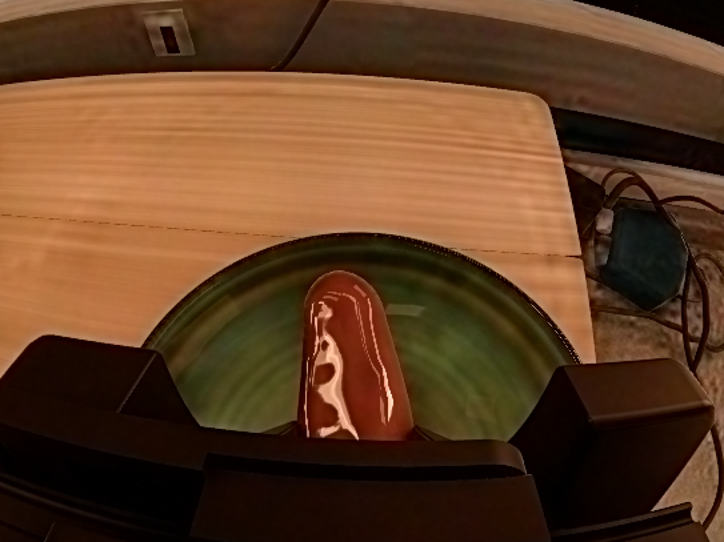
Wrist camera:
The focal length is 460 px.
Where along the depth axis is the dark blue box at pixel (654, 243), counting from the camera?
27.9 inches
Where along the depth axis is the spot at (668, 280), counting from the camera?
26.7 inches
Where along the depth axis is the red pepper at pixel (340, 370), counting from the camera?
5.6 inches
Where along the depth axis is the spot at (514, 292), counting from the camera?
7.3 inches
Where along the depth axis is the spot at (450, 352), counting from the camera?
8.2 inches
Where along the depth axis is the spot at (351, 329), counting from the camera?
5.8 inches
